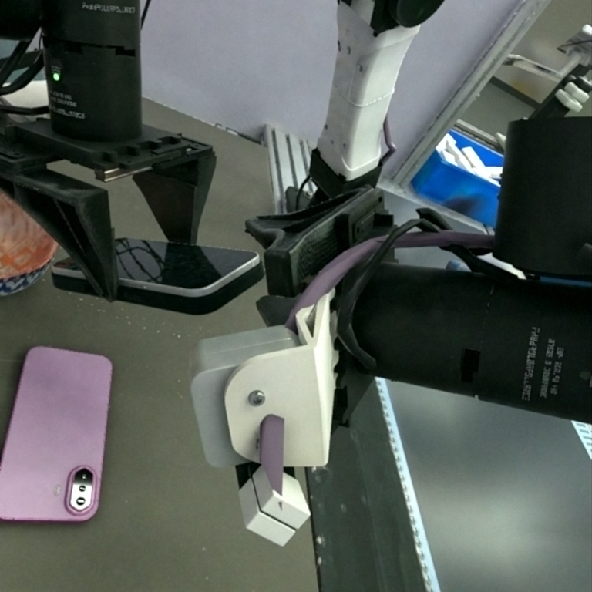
Question: Find the distance between the black phone case @ <184, 304> and the camera.
Answer: about 12.3 in

Question: How much distance separates the camera from the spot at <112, 578>?
Answer: about 14.3 in

Question: distance from camera to the spot at <286, 152>?
Answer: about 36.2 in

Question: Quick one: depth of the pink phone @ <57, 483>?
Answer: about 14.9 in

